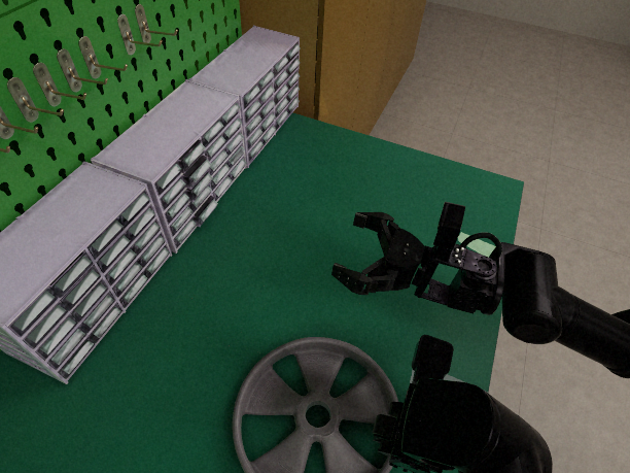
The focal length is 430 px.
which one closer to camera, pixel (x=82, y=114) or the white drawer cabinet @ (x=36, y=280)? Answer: The white drawer cabinet @ (x=36, y=280)
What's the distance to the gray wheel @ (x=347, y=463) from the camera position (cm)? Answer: About 70.5 cm
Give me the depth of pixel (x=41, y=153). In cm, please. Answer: About 75.1 cm
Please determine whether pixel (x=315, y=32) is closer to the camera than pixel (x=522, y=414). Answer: Yes
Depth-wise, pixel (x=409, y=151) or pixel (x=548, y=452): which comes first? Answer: Pixel (x=548, y=452)
